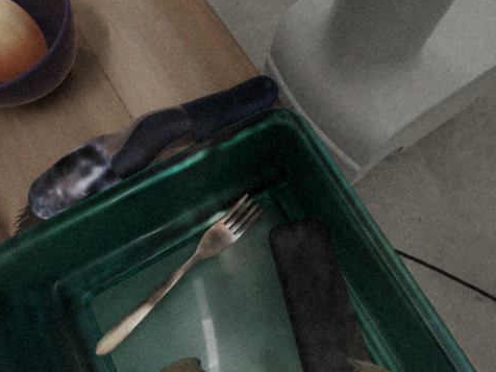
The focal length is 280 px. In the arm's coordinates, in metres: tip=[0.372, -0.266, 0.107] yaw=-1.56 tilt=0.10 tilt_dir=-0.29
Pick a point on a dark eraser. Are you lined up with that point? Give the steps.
Dark eraser: pixel (325, 347)
Where the gripper would land: (266, 343)
Offset right in the image ≈ 0.043 m
Offset up in the image ≈ 0.005 m
Image right, in the arm's axes = (cos(yaw), sin(yaw)) = (cos(-1.56), sin(-1.56)) = (0.011, -1.000)
Image up, in the arm's axes = (-sin(yaw), cos(yaw)) = (1.000, 0.011)
Move = offset right · image right + offset up · image up = 0.043 · (0.011, -1.000) + 0.005 · (1.000, 0.011) = (0.005, -0.043) m
Goal = tip + move = (0.372, -0.266) + (0.005, -0.043) = (0.377, -0.309) m
Distance to move = √(0.005² + (-0.043)²) = 0.043 m
Lined up (within 0.02 m)? 0.043 ≥ 0.02, so no
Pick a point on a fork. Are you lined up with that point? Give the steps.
Fork: pixel (223, 234)
Where the gripper would land: (266, 343)
Offset right in the image ≈ -0.040 m
Offset up in the image ≈ 0.093 m
Image right, in the arm's axes = (cos(yaw), sin(yaw)) = (cos(-1.56), sin(-1.56)) = (0.011, -1.000)
Image up, in the arm's axes = (-sin(yaw), cos(yaw)) = (1.000, 0.011)
Move = offset right · image right + offset up · image up = -0.040 · (0.011, -1.000) + 0.093 · (1.000, 0.011) = (0.093, 0.041) m
Goal = tip + move = (0.372, -0.266) + (0.093, 0.041) = (0.465, -0.225) m
Distance to move = √(0.093² + 0.041²) = 0.102 m
Lined up (within 0.02 m)? 0.102 ≥ 0.02, so no
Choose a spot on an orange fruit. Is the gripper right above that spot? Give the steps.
Orange fruit: pixel (8, 32)
Where the gripper would land: (266, 343)
Offset right in the image ≈ -0.222 m
Offset up in the image ≈ 0.258 m
Image right, in the arm's axes = (cos(yaw), sin(yaw)) = (cos(-1.56), sin(-1.56)) = (0.011, -1.000)
Image up, in the arm's axes = (-sin(yaw), cos(yaw)) = (1.000, 0.011)
Move = offset right · image right + offset up · image up = -0.222 · (0.011, -1.000) + 0.258 · (1.000, 0.011) = (0.256, 0.225) m
Goal = tip + move = (0.372, -0.266) + (0.256, 0.225) = (0.628, -0.041) m
Distance to move = √(0.256² + 0.225²) = 0.341 m
Lined up (within 0.02 m)? 0.341 ≥ 0.02, so no
